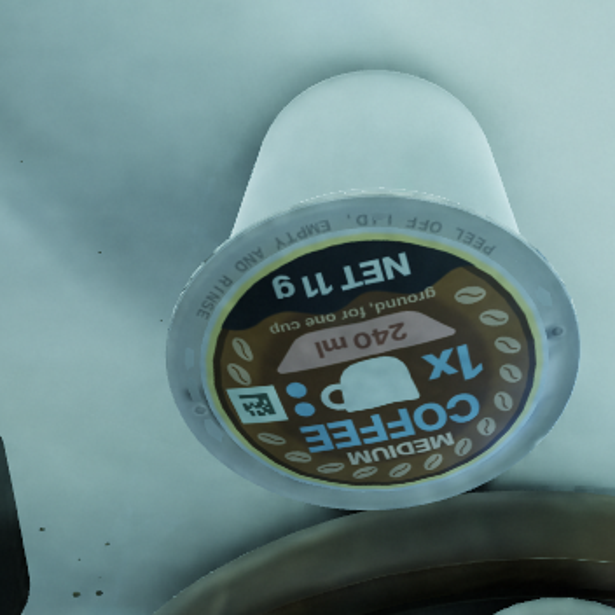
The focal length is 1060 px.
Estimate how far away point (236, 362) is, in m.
0.13
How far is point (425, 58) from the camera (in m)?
0.16
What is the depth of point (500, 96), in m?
0.16
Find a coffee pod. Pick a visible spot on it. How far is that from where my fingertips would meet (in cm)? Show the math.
Where the fingertips would meet: pixel (375, 462), depth ~ 12.0 cm
Coffee pod: pixel (357, 338), depth ~ 12.3 cm
Forward = object depth - fingertip depth = 12.3 - 12.0 = 0.3 cm
Right of the fingertips ~ -0.2 cm
Down from the fingertips ~ -1.4 cm
Distance = sqrt(forward**2 + right**2 + down**2) = sqrt(0.3**2 + (-0.2)**2 + (-1.4)**2) = 1.4 cm
